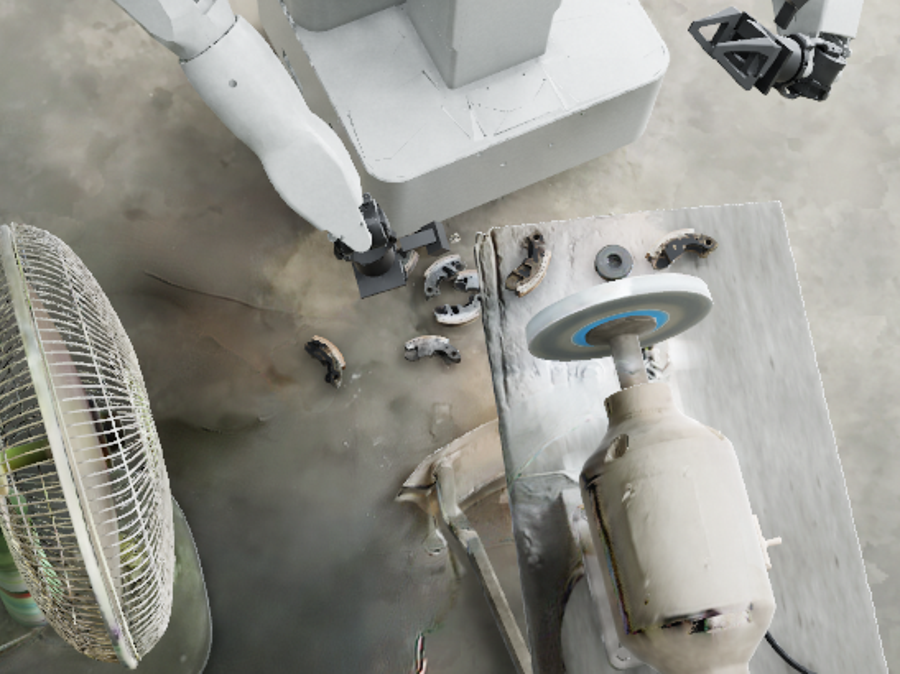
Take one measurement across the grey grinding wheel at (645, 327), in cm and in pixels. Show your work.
Real size ≈ 20.1 cm
Edges: (533, 356), (710, 312)
Size in pixels = √((710 - 533)² + (356 - 312)²) = 182 px
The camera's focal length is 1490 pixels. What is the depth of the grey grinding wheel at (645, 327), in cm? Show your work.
Depth = focal length · real size / size in pixels = 1490 · 20.1 / 182 = 164.6 cm
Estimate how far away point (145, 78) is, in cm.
244.8
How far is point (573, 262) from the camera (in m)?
1.824
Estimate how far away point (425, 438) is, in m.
2.231
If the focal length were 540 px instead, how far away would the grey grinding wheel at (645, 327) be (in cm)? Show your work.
Depth = focal length · real size / size in pixels = 540 · 20.1 / 182 = 59.6 cm
